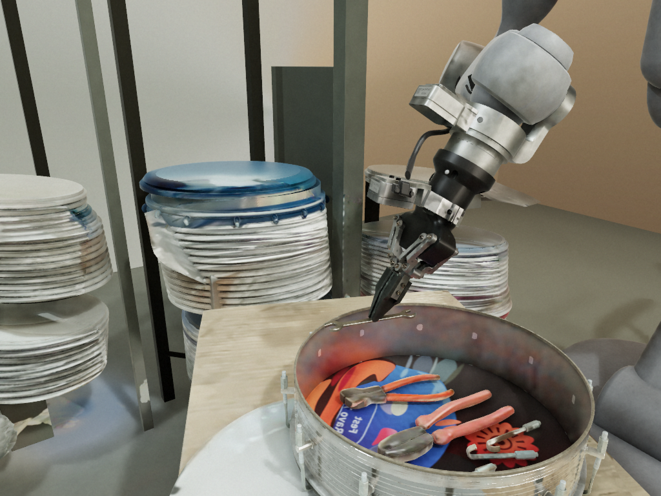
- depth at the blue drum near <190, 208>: 90.2 centimetres
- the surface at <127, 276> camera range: 109.6 centimetres
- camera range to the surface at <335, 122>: 97.4 centimetres
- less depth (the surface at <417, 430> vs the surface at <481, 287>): the surface at <417, 430>
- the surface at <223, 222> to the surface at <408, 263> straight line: 46.2 centimetres
